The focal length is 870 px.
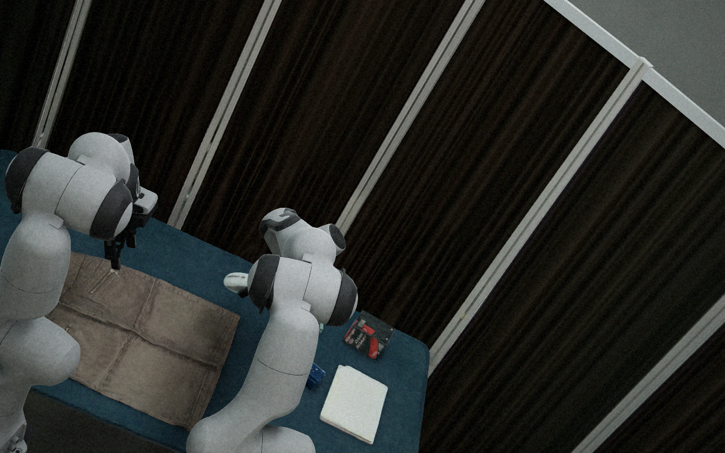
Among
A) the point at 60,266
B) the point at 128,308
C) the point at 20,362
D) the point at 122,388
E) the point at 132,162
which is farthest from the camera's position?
the point at 128,308

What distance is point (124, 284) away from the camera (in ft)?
7.63

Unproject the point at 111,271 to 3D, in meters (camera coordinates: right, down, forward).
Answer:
(-0.673, 0.121, 2.339)

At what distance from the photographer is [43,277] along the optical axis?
4.841ft

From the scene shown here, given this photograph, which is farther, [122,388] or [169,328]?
[169,328]

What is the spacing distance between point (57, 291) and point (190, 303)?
85.4 cm

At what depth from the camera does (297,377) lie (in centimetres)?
161.8

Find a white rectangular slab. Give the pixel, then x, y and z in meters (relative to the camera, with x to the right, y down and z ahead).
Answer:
(352, 402), at (-0.029, 0.479, 2.375)

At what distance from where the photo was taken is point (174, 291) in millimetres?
2383

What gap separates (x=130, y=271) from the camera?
2.37m

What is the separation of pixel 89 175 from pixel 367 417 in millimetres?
1162

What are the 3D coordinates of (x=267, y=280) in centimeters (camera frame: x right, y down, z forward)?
(-18.1, 10.3, 165.3)

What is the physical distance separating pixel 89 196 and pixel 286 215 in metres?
0.57

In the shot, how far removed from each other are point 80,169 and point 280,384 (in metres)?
0.52

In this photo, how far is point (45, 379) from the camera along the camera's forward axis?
161.0 cm

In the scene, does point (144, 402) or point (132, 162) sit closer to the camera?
point (132, 162)

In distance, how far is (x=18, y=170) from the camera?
1461 mm

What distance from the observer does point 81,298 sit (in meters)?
2.23
